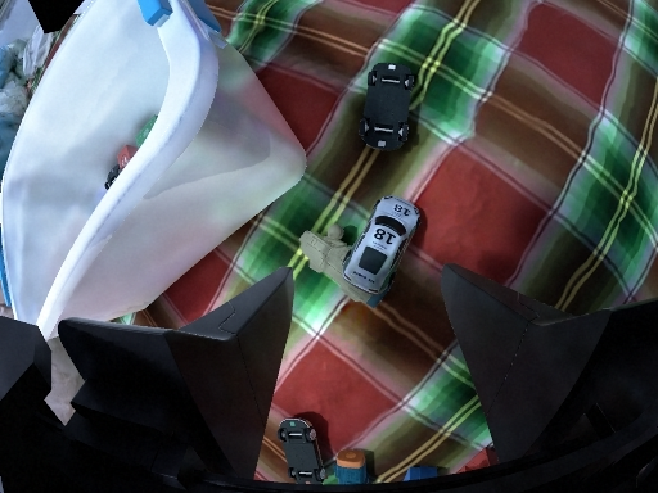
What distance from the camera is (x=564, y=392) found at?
44 millimetres

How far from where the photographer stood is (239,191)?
0.15 m

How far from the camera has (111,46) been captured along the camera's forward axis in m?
0.15

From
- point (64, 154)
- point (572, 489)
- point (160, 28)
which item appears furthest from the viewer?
point (64, 154)

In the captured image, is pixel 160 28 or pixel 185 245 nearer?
pixel 160 28

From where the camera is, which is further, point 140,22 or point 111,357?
point 140,22

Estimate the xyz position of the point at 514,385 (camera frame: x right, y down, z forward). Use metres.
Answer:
(0.047, 0.035, 0.062)

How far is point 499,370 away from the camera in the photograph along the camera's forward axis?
6.9 cm

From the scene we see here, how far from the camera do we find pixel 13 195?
0.17 m

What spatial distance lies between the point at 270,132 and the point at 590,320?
0.478 ft

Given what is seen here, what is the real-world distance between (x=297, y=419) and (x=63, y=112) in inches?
11.88

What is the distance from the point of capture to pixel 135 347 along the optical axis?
3.9 centimetres

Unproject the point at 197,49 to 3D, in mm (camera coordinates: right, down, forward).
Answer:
(-39, -59, 72)

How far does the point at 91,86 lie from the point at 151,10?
0.16m

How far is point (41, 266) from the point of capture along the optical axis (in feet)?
0.59

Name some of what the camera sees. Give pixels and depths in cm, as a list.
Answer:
- upturned dark toy car (301, 443): 18.8 cm
- upturned black toy car (386, 94): 16.5 cm

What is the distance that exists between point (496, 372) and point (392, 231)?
0.305ft

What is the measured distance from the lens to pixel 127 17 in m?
0.14
